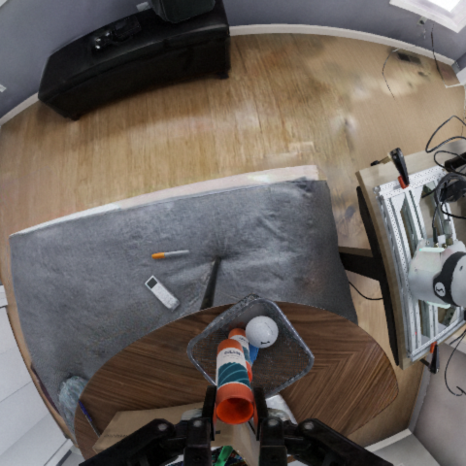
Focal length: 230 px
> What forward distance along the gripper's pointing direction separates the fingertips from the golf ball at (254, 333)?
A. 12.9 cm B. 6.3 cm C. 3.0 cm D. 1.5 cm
A
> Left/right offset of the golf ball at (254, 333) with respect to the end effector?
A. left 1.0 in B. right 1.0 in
B
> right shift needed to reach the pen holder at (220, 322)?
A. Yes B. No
B
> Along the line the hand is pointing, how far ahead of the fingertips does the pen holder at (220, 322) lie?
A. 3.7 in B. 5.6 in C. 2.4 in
C
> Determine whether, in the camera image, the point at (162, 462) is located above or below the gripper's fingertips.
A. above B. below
B
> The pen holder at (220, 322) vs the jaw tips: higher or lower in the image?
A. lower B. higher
B
